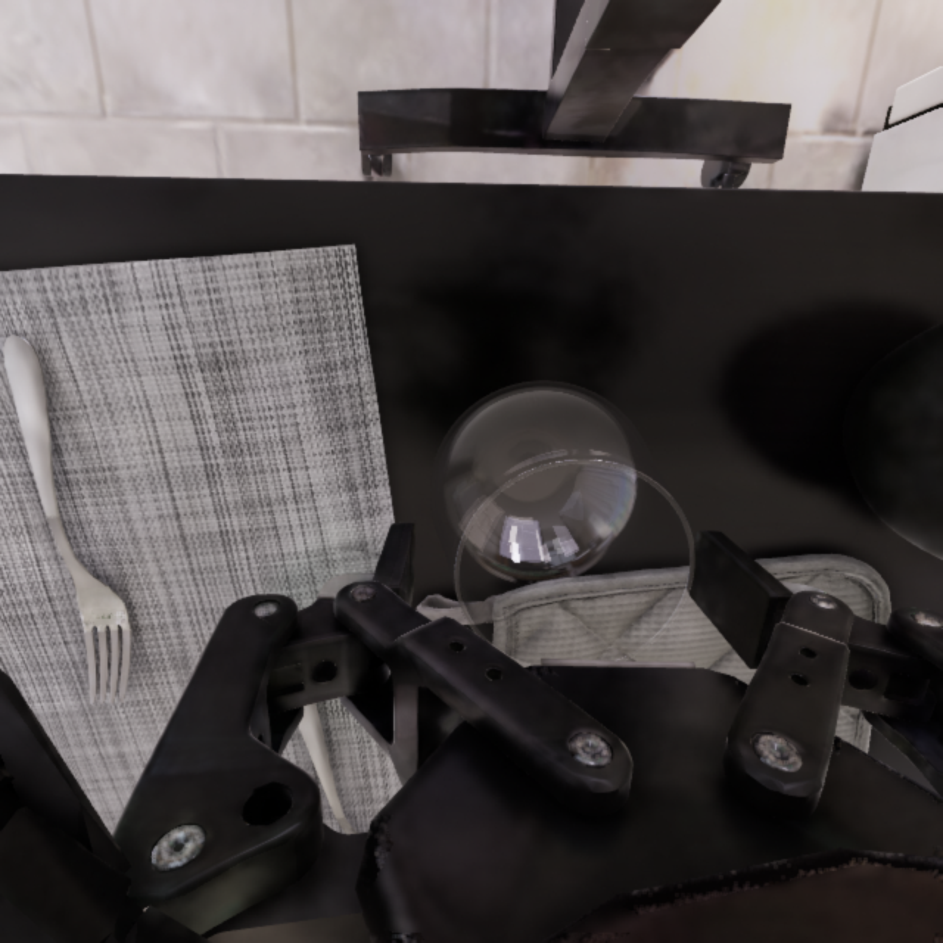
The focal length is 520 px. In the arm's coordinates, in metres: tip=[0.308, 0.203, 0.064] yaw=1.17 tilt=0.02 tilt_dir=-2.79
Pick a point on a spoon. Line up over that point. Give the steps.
Spoon: pixel (313, 722)
Where the gripper would land: (520, 468)
Error right in the image ≈ -0.103 m
Error up in the image ≈ -0.149 m
Image right, in the arm's axes = (cos(yaw), sin(yaw)) = (cos(1.17), sin(1.17)) = (0.390, 0.921)
Image up, in the arm's axes = (-sin(yaw), cos(yaw)) = (-0.921, 0.390)
Move = error right × image right + error up × image up = -0.103 × (0.390, 0.921) + (-0.149) × (-0.921, 0.390) = (0.097, -0.153) m
New position = tip + move = (0.308, 0.203) + (0.097, -0.153) = (0.405, 0.050) m
Length of the move = √(0.097² + (-0.153)²) = 0.181 m
Lined up before moving (within 0.02 m)? 0.181 ≥ 0.02, so no
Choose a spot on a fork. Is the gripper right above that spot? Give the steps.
Fork: pixel (19, 354)
Where the gripper would land: (520, 468)
Error right in the image ≈ -0.220 m
Error up in the image ≈ 0.043 m
Image right, in the arm's axes = (cos(yaw), sin(yaw)) = (cos(1.17), sin(1.17)) = (0.390, 0.921)
Image up, in the arm's axes = (-sin(yaw), cos(yaw)) = (-0.921, 0.390)
Move = error right × image right + error up × image up = -0.220 × (0.390, 0.921) + 0.043 × (-0.921, 0.390) = (-0.125, -0.186) m
New position = tip + move = (0.308, 0.203) + (-0.125, -0.186) = (0.183, 0.017) m
Length of the move = √((-0.125)² + (-0.186)²) = 0.224 m
Lined up (within 0.02 m)? 0.224 ≥ 0.02, so no
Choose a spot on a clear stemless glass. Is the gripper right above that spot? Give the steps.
Clear stemless glass: pixel (568, 579)
Where the gripper would land: (520, 468)
Error right in the image ≈ 0.020 m
Error up in the image ≈ -0.040 m
Image right, in the arm's axes = (cos(yaw), sin(yaw)) = (cos(1.17), sin(1.17)) = (0.390, 0.921)
Image up, in the arm's axes = (-sin(yaw), cos(yaw)) = (-0.921, 0.390)
Move = error right × image right + error up × image up = 0.020 × (0.390, 0.921) + (-0.040) × (-0.921, 0.390) = (0.045, 0.003) m
New position = tip + move = (0.308, 0.203) + (0.045, 0.003) = (0.353, 0.206) m
Length of the move = √(0.045² + 0.003²) = 0.045 m
Lined up (within 0.02 m)? 0.045 ≥ 0.02, so no
